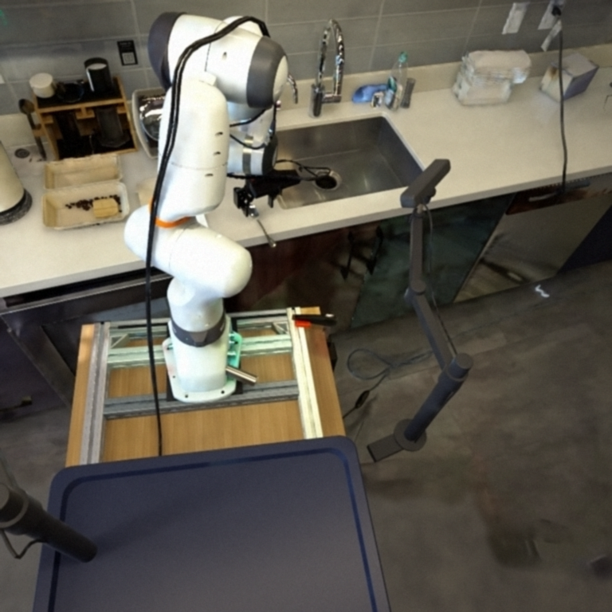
Query: What depth would a depth sensor at the camera report for the dish soap bottle at x=397, y=90? Answer in feet. Reply in plain English.
Result: Close to 6.0 feet.
Query: Estimate the distance that separates the dish soap bottle at x=397, y=90 and the large faucet spout at x=339, y=81. Answer in feet. Reply in plain English.
Result: I get 1.3 feet.
Query: Is the takeout container at x=107, y=174 nearer to the point the photo was taken from than the point at x=315, y=184?
Result: Yes
Query: Distance from camera: which is greater, the point at x=501, y=118 or the large faucet spout at x=339, y=81? Reply in plain English.
Result: It would be the point at x=501, y=118.
